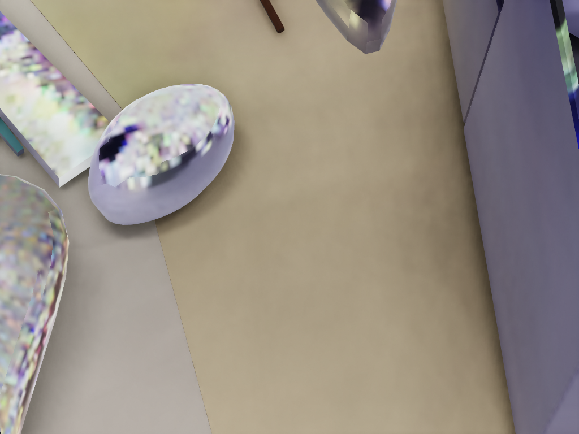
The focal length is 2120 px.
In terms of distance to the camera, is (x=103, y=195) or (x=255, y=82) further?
(x=255, y=82)

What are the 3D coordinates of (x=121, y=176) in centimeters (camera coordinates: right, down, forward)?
(-5.1, -1.2, 64.7)

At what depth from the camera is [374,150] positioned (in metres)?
0.691

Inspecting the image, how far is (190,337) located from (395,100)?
0.108 metres

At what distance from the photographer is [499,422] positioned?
2.149 ft

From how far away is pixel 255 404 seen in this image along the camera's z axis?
2.140 ft

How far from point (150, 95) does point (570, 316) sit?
0.161 metres

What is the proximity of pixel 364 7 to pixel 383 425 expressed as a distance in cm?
20.5

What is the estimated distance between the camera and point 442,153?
692mm

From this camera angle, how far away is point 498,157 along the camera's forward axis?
64.2cm

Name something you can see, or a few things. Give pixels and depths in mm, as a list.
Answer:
- thin dark brown cord [273,17]: 705 mm
- thin rectangular stick [13,146]: 678 mm

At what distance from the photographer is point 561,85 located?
556 millimetres

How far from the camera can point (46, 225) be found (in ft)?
2.051

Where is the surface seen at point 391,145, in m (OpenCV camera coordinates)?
(0.033, -0.023, 0.692)

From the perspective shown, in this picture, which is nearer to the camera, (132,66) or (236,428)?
(236,428)

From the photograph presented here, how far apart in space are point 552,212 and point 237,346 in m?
0.126

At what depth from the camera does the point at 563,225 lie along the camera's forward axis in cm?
56.7

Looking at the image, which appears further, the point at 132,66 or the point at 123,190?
the point at 132,66
